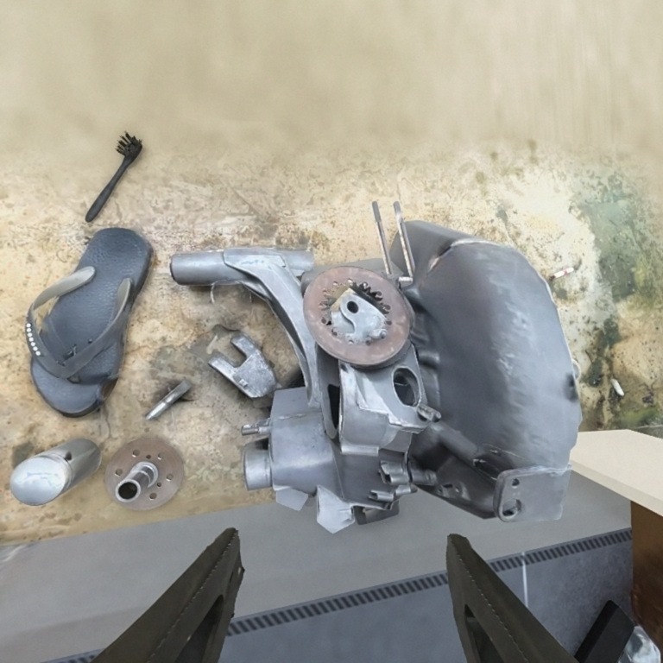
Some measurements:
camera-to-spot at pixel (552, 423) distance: 15 centimetres
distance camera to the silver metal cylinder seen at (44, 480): 31 centimetres
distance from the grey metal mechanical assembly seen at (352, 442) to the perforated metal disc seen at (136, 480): 32 centimetres
